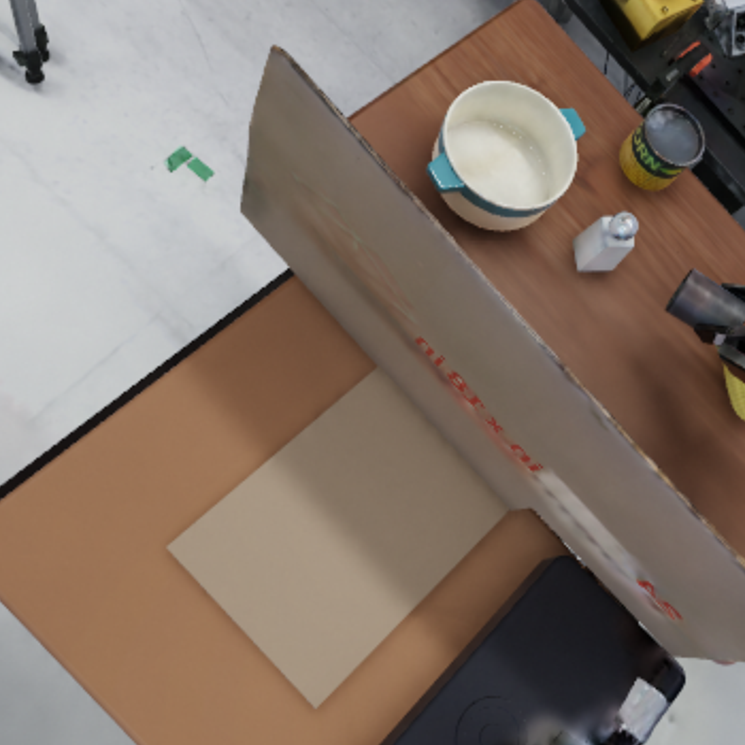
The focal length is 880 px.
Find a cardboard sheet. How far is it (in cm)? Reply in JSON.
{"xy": [439, 435], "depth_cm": 87.9}
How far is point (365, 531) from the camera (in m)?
0.831
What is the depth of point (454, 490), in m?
0.869
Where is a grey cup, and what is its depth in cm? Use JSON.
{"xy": [699, 303], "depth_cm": 75.8}
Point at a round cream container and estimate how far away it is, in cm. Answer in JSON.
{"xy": [499, 152], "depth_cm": 83.9}
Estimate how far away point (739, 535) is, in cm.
81.9
